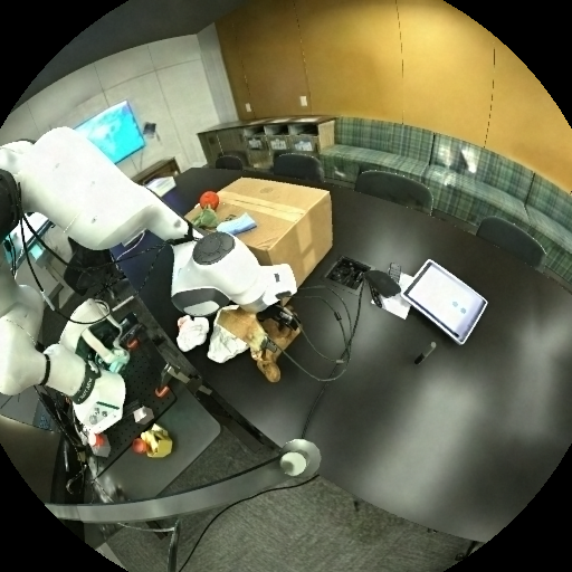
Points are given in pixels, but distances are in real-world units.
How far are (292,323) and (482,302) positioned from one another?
647mm

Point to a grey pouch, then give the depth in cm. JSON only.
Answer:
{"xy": [391, 287], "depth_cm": 72.0}

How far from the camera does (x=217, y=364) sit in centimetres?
67.6

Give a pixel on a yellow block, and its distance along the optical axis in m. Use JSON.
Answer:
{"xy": [151, 441], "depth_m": 0.378}

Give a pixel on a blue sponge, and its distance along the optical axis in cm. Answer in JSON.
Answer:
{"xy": [232, 228], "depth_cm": 63.1}

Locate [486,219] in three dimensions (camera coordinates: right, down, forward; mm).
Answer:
(1076, -357, 828)

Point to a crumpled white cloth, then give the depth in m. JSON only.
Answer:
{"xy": [191, 327], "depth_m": 0.702}

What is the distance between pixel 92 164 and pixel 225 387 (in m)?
0.65

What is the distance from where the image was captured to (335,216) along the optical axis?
3.498ft

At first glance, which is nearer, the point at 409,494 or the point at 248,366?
the point at 409,494

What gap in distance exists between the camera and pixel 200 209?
0.81m

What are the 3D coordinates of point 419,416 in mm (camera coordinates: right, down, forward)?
(369, 360, 471)

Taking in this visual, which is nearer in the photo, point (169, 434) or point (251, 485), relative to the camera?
point (251, 485)

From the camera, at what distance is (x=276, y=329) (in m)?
0.60

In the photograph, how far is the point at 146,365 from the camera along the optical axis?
0.57m

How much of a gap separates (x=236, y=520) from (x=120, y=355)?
116.3 centimetres

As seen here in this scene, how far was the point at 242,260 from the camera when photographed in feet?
1.14

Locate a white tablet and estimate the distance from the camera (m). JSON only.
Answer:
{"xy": [459, 301], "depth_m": 0.589}

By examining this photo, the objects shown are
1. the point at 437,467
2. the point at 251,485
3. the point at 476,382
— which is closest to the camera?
the point at 251,485

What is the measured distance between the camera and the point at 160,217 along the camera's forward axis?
1.073 feet

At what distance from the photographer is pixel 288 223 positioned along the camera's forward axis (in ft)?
2.08

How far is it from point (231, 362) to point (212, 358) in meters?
0.06
